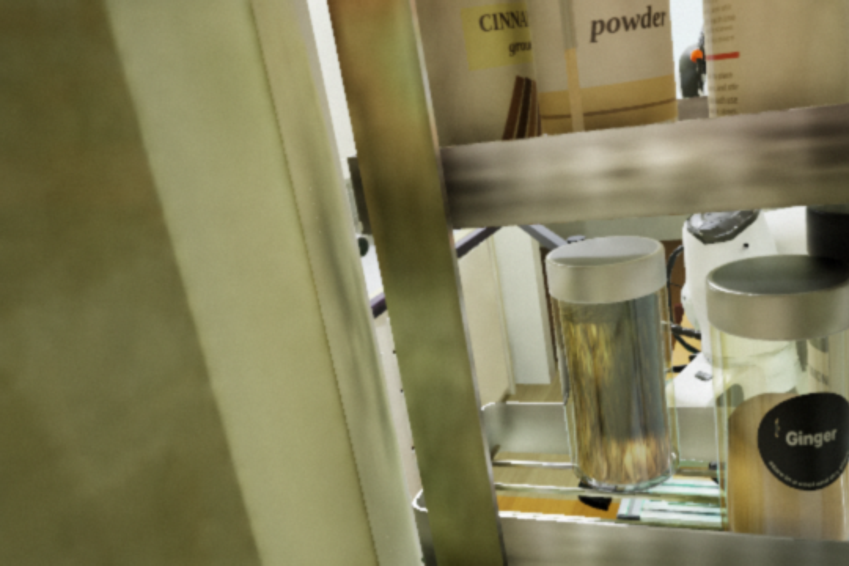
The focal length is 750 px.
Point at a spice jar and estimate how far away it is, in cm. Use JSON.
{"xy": [618, 343], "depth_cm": 26.7}
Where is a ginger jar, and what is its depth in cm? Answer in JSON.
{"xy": [788, 488], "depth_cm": 22.5}
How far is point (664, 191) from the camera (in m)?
0.203
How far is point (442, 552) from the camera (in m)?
0.264
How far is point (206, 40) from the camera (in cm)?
21.9
